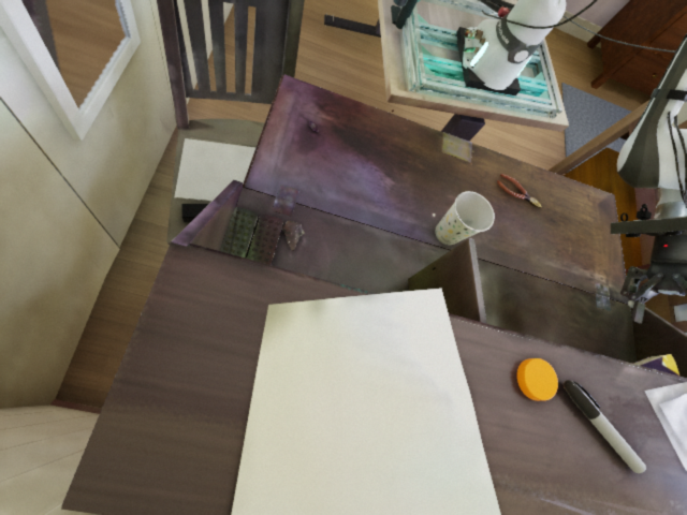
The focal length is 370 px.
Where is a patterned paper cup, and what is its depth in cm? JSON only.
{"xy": [458, 222], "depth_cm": 73.9}
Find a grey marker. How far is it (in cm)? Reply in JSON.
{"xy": [616, 444], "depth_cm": 47.7}
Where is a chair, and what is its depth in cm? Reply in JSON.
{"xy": [271, 31], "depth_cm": 97.2}
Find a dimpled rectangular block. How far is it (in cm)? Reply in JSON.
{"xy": [263, 245], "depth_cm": 70.1}
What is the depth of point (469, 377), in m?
0.471
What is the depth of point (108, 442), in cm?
35.3
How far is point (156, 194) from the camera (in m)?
1.519
